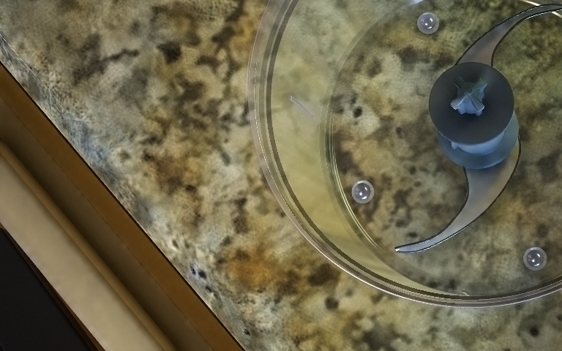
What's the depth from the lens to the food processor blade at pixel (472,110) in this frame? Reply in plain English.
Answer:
The food processor blade at pixel (472,110) sits 479 millimetres from the camera.
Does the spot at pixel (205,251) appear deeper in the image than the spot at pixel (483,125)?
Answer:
yep
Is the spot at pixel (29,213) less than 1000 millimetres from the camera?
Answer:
yep
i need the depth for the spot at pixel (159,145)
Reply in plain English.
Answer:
The spot at pixel (159,145) appears at a camera distance of 578 millimetres.
